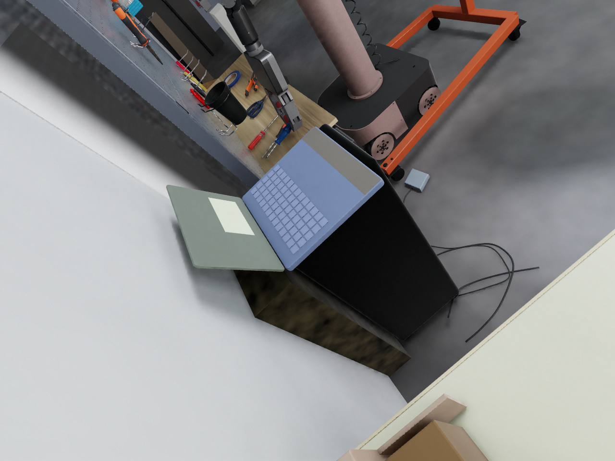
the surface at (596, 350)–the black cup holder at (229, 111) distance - 1.049 m
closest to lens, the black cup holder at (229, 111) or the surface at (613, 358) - the surface at (613, 358)
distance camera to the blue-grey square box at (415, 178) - 1.615 m
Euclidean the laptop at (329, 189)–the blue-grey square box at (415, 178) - 1.043 m
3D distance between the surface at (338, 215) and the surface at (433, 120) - 1.202 m
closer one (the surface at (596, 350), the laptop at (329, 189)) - the surface at (596, 350)
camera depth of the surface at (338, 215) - 0.648 m
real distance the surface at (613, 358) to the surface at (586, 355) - 0.025 m
